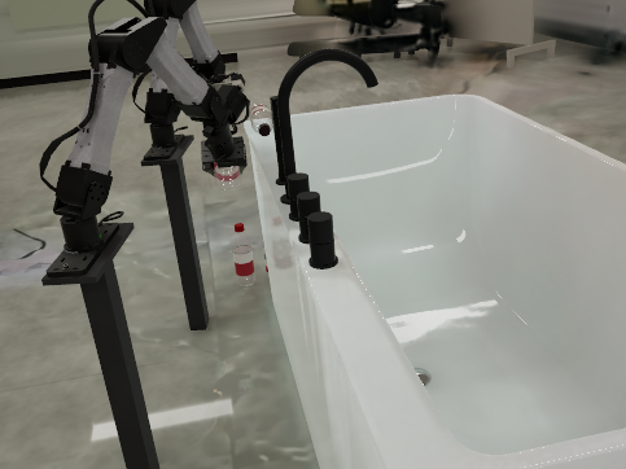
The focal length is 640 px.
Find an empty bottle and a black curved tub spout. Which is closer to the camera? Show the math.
Empty bottle: at (239, 244), depth ≈ 212.2 cm
Black curved tub spout: at (364, 68), depth ≈ 126.3 cm
Compare the depths: 126.3 < 212.2
Closer to the camera: black curved tub spout
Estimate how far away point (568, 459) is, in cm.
64.3
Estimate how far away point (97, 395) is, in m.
1.707
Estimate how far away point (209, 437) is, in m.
1.529
